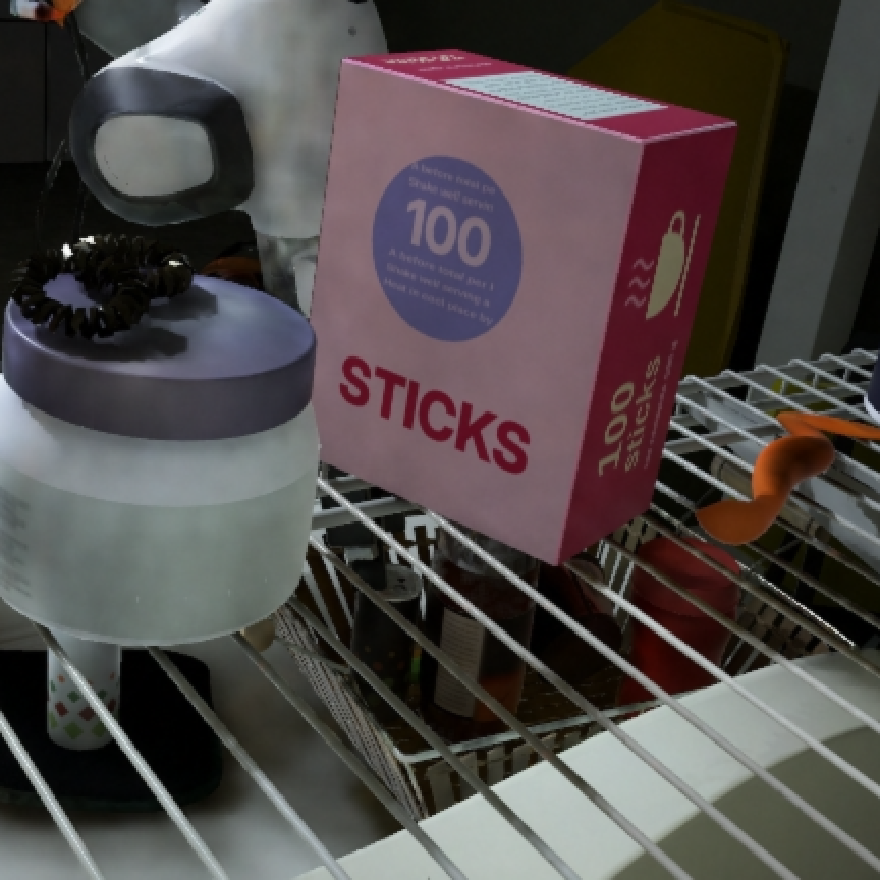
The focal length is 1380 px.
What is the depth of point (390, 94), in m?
0.457
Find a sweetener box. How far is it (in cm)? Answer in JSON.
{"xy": [524, 347], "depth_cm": 45.0}
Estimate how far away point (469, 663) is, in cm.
82.1
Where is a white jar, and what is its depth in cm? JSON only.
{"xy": [102, 534], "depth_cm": 37.0}
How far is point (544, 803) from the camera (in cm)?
64.4
